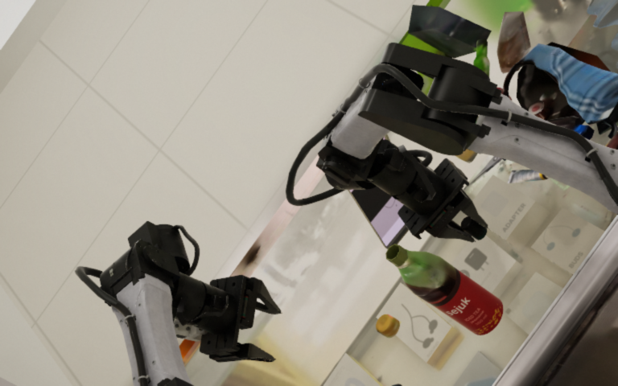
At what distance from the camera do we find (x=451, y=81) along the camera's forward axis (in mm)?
1810

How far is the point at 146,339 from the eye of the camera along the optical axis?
6.225 feet

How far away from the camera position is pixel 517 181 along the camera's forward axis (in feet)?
7.182

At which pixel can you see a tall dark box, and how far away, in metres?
[458,38], 2.375 metres

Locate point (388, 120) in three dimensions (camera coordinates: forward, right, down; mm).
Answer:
(1815, 89, -82)

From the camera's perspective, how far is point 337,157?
203.1cm

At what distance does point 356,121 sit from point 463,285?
0.919ft

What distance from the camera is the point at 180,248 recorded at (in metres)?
2.088

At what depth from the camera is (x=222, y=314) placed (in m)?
2.045

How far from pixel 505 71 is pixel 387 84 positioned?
0.506m

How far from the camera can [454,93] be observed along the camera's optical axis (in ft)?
5.919

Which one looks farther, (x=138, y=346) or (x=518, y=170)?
(x=518, y=170)

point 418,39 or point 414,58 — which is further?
point 418,39

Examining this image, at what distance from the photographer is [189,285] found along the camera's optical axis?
2.043m

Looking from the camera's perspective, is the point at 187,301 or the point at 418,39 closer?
the point at 187,301

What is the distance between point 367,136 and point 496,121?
0.204 meters

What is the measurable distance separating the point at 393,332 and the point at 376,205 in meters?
0.233

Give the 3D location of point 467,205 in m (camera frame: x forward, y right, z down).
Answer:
(2.125, 0.207, 0.016)
